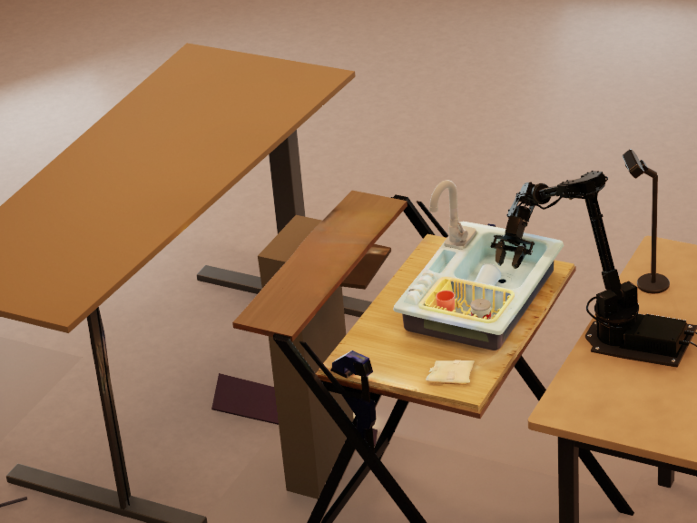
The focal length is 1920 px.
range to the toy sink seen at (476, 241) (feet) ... 15
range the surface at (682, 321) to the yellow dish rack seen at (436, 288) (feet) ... 2
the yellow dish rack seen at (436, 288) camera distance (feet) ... 14
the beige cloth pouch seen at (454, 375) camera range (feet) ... 14
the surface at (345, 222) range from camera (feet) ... 15
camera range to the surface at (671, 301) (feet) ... 15
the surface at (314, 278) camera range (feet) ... 15
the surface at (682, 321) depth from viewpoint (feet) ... 14
